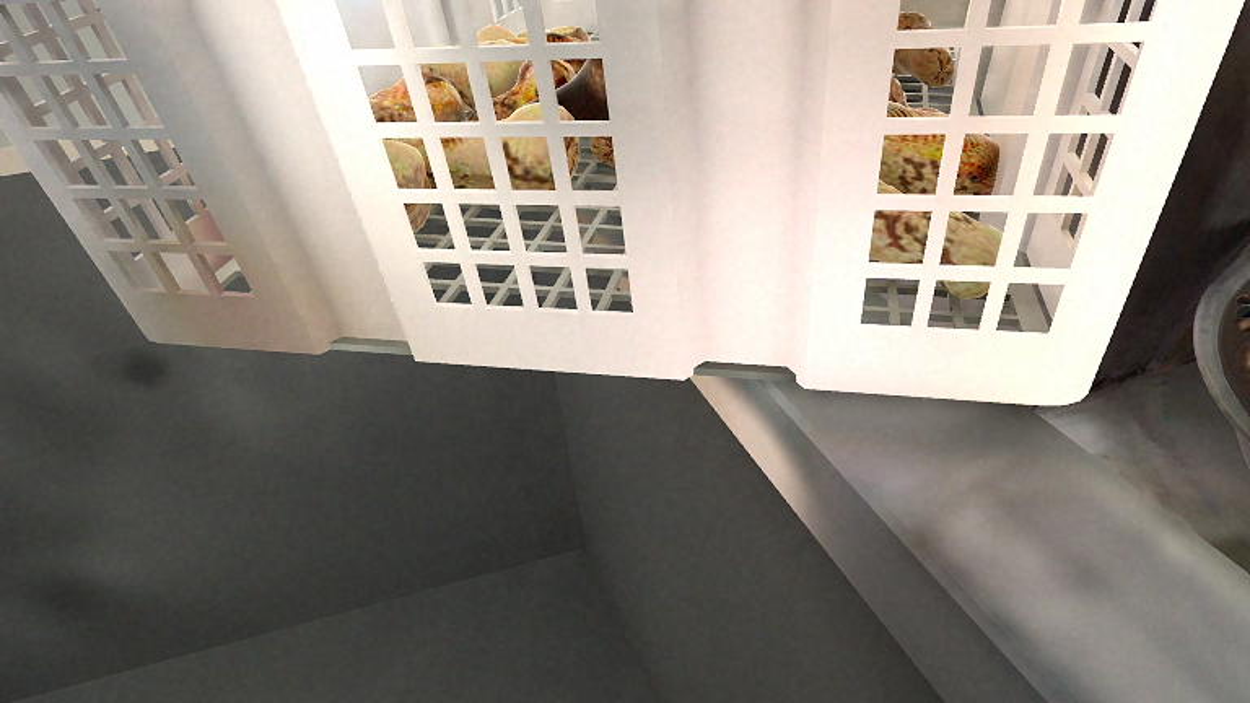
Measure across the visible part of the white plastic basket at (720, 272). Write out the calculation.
Actual size ≈ 30.2 cm
Opposite edges: (52, 202), (1164, 202)
Size in pixels = 1164 − 52 = 1112 px
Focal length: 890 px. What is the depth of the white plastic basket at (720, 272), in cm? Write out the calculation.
Depth = focal length × actual size / size in pixels = 890 × 30.2 / 1112 = 24.2 cm
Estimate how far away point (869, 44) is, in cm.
17.6
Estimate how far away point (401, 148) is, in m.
0.31
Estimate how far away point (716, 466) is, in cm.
31.3
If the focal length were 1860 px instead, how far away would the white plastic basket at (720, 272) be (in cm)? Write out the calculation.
Depth = focal length × actual size / size in pixels = 1860 × 30.2 / 1112 = 50.5 cm
